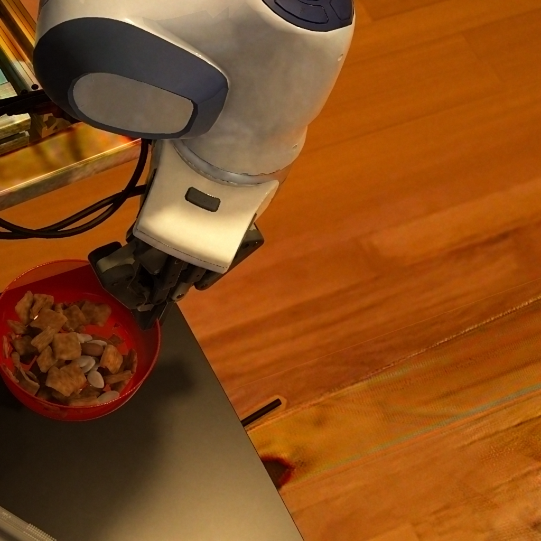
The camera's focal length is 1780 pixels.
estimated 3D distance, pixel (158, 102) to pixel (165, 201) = 8.3 cm.
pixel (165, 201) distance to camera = 107.2 cm.
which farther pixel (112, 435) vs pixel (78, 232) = Pixel (112, 435).
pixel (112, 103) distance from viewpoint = 101.1 cm.
